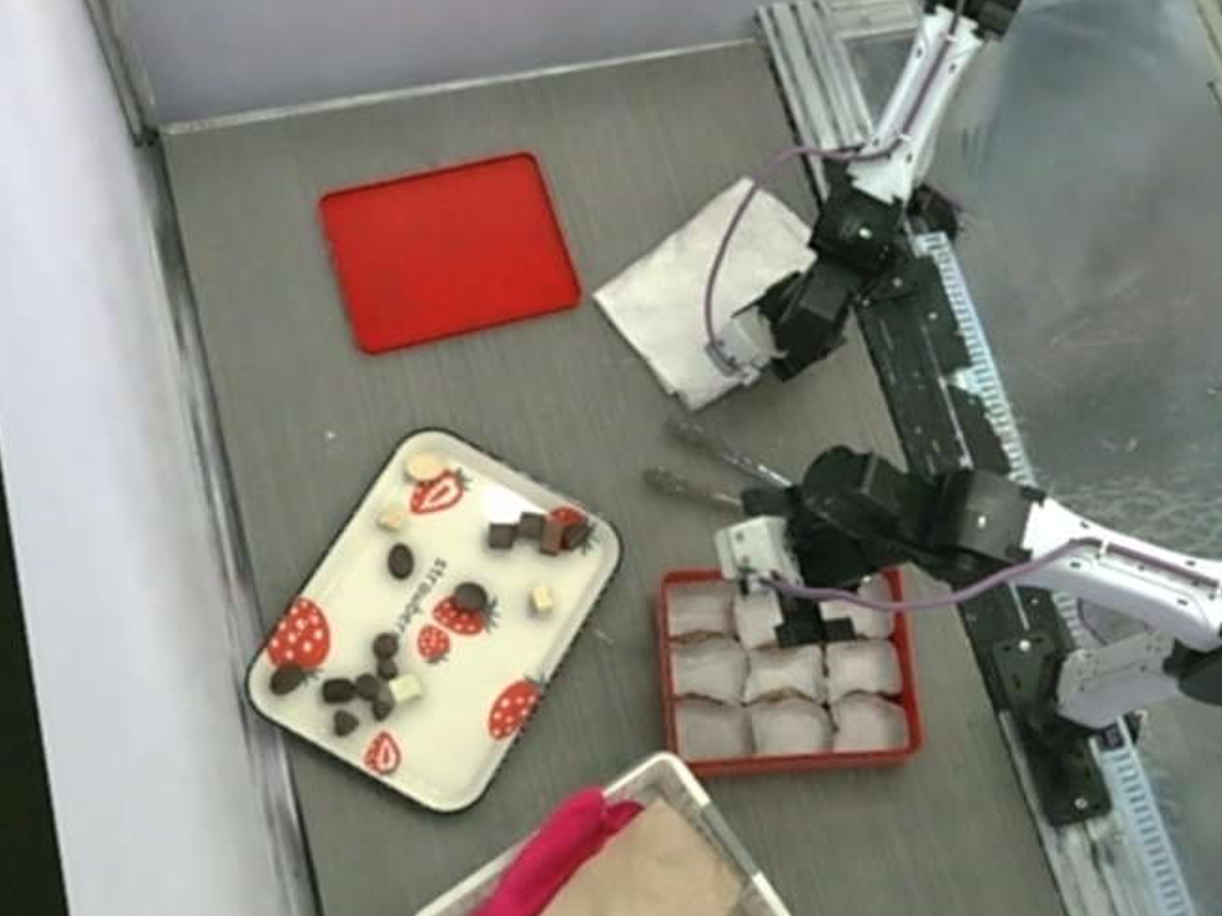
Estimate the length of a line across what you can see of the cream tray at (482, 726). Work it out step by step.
True size ≈ 35.1 cm
Opposite edges: (345, 766), (520, 468)
Size in pixels = √((520 − 345)² + (766 − 468)²) = 346 px
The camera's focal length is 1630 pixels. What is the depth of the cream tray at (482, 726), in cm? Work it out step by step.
Depth = focal length × true size / size in pixels = 1630 × 35.1 / 346 = 165.4 cm
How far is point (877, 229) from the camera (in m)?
1.53
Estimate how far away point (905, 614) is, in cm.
172.1
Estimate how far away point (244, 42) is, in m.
1.77
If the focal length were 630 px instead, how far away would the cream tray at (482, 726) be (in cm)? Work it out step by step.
Depth = focal length × true size / size in pixels = 630 × 35.1 / 346 = 63.9 cm
